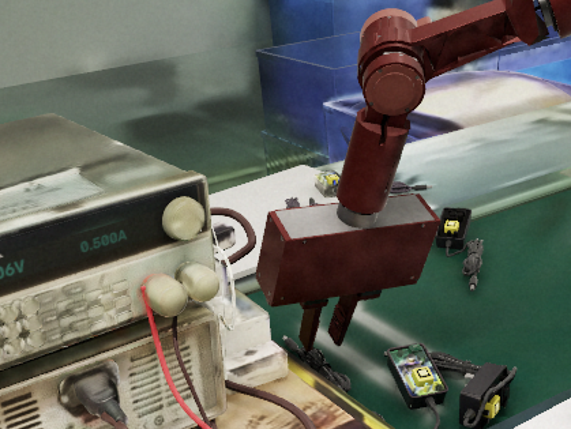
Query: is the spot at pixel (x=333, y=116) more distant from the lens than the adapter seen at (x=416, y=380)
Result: Yes.
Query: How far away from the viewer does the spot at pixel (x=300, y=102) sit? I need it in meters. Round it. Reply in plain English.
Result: Roughly 2.60 m from the viewpoint.
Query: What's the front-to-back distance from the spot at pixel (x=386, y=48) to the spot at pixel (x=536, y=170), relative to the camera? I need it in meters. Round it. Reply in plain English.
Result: The gap is 0.79 m.
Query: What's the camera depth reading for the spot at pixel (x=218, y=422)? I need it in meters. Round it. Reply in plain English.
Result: The spot at pixel (x=218, y=422) sits about 0.71 m away.
